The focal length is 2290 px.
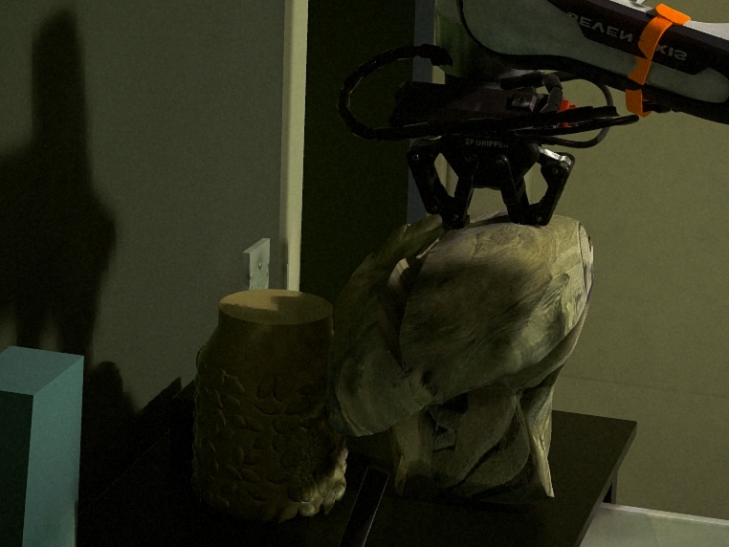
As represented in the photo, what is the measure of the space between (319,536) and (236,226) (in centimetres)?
53.5

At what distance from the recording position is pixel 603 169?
3268mm

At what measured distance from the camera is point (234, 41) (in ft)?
7.718

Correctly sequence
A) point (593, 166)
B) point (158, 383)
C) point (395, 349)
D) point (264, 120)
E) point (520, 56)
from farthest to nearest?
1. point (593, 166)
2. point (264, 120)
3. point (158, 383)
4. point (395, 349)
5. point (520, 56)

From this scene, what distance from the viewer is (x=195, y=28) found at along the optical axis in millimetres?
2236

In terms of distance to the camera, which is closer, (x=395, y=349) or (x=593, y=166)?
(x=395, y=349)

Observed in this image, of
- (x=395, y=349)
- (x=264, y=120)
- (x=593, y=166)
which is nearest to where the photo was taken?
(x=395, y=349)

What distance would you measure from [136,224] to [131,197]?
0.032 meters

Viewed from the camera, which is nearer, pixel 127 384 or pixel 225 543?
pixel 225 543

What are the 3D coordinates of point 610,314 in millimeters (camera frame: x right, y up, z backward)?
(357, -59, -3321)

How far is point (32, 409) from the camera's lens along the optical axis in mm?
1643

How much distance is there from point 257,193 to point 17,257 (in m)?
0.621

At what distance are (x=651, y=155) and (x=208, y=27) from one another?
3.662ft

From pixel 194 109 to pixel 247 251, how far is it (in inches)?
9.79

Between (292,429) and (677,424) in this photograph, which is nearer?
(292,429)

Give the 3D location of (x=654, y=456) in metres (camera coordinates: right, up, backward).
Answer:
(0.425, -0.268, -3.355)

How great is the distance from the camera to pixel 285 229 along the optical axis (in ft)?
8.437

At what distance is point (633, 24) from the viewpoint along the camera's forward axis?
1.605 m

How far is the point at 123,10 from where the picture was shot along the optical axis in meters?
2.052

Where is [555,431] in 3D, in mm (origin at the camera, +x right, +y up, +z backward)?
(186, -154, -2235)

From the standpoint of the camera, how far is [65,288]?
1.997 m

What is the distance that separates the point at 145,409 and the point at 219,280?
0.715 ft

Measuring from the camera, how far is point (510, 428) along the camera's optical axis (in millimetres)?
2011
